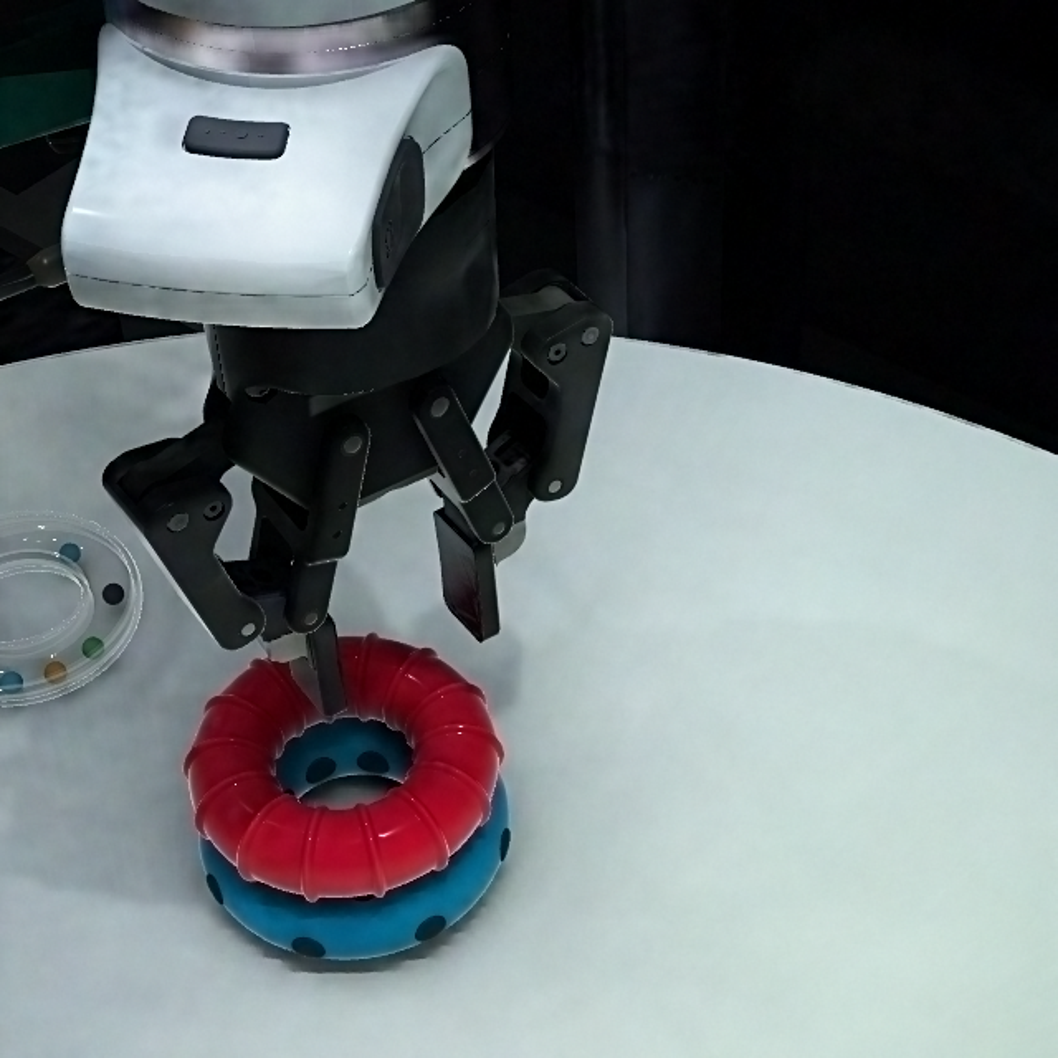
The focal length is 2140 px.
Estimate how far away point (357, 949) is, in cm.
63.5
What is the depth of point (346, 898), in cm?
63.3
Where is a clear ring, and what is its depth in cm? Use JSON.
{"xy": [45, 671], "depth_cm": 71.3}
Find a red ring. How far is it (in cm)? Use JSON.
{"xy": [445, 787], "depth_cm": 62.7}
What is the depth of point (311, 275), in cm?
42.5
